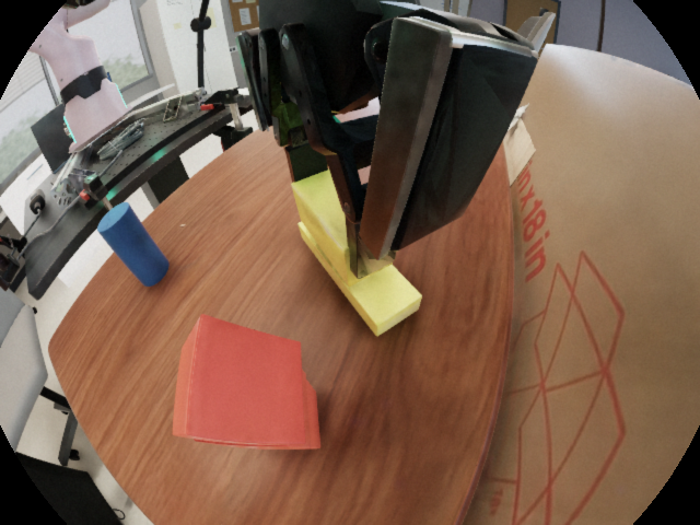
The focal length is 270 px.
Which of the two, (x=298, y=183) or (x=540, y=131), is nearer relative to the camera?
(x=298, y=183)

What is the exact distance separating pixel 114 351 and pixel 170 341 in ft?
0.185

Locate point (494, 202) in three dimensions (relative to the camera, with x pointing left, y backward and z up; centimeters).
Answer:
(-12.5, -20.2, 5.1)

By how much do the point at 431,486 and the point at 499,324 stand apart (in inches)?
3.70

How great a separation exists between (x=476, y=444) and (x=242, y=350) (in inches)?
4.40

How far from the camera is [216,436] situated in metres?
0.041

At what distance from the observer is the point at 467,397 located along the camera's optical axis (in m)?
0.109

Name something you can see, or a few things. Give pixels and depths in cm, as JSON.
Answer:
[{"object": "red block", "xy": [254, 404], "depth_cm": 5.2}, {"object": "blue cylinder block", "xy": [151, 269], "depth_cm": 15.7}]

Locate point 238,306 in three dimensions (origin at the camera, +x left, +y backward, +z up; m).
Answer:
(0.068, -0.151, -0.027)

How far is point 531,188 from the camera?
0.213m

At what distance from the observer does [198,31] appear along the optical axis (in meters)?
0.423

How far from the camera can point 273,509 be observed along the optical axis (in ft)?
0.260

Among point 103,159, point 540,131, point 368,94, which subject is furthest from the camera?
point 103,159

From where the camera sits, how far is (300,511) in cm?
7.9

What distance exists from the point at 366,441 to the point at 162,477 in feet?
0.371

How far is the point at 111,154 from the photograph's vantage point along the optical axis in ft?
1.033

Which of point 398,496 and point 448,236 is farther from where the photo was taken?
point 448,236

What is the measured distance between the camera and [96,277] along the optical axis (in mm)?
175
